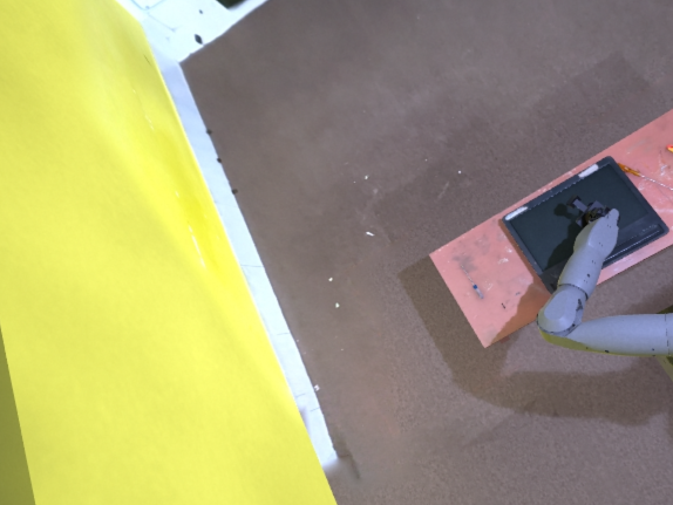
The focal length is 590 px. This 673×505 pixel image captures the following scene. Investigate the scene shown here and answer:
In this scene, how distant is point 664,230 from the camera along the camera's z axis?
2058 mm

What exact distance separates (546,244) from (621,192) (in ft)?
1.06

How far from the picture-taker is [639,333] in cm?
157.9

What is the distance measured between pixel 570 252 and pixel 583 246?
1.036ft

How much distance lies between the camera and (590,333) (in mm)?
1652

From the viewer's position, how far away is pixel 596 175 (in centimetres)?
219.4

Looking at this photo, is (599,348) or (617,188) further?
(617,188)

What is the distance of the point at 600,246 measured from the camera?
1.84 m

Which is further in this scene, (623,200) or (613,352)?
(623,200)

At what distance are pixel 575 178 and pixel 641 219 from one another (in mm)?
275

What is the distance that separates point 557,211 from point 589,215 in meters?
0.22

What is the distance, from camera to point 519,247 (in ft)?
7.29

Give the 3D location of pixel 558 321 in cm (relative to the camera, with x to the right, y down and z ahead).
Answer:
(65.5, 20.0, 170.9)

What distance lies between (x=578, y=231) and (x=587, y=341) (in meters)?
0.63

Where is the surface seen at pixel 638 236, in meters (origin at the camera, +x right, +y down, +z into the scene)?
(1.083, -0.059, 2.084)

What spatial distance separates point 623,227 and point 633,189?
0.15 m

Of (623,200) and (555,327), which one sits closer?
(555,327)

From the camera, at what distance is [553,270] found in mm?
2156

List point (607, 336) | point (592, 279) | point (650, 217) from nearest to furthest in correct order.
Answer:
point (607, 336), point (592, 279), point (650, 217)

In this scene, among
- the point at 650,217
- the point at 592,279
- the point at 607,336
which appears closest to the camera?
the point at 607,336

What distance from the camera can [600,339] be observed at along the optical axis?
64.30 inches

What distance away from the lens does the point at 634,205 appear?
2.12 m

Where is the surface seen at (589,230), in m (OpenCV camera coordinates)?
(0.818, -0.071, 1.874)
